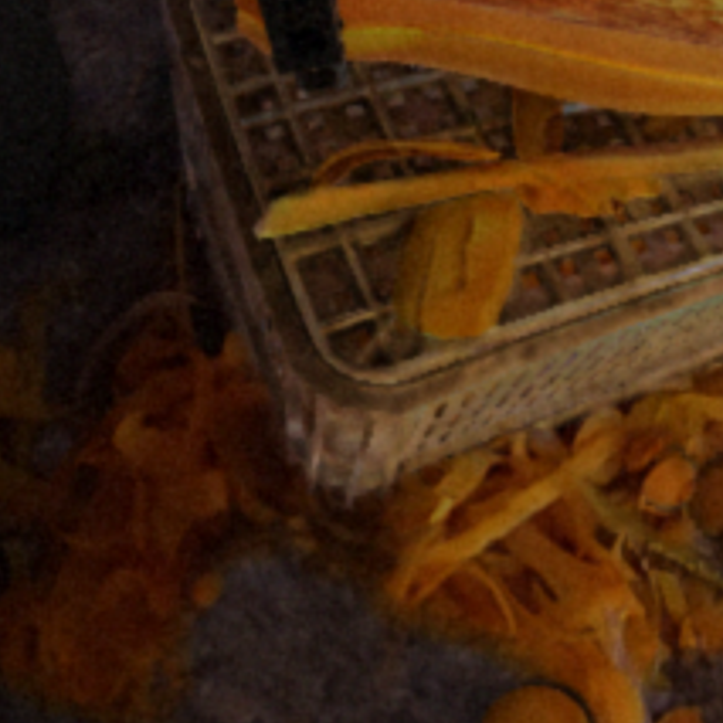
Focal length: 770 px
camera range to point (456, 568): 49.3 cm
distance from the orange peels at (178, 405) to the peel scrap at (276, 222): 27.1 cm
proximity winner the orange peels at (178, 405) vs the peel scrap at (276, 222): the peel scrap
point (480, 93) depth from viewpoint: 39.1 cm
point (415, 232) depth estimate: 34.8 cm
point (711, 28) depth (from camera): 36.2 cm
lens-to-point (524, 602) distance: 49.3 cm
